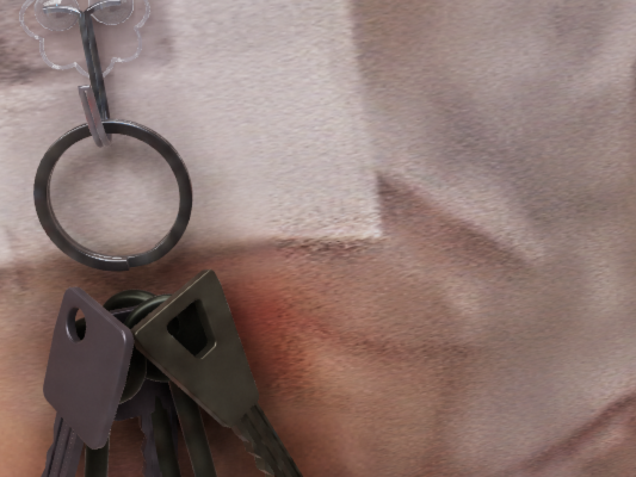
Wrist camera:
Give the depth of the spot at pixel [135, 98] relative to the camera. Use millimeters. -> 138 millimeters from the camera.
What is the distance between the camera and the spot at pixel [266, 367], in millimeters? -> 158 millimeters, roughly.
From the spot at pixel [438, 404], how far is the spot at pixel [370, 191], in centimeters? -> Roughly 5.4 centimeters.
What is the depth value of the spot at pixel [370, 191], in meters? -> Roughly 0.150 meters from the viewpoint.
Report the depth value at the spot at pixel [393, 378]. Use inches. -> I'd estimate 6.4 inches.
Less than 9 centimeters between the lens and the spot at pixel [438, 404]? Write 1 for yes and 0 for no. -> 0
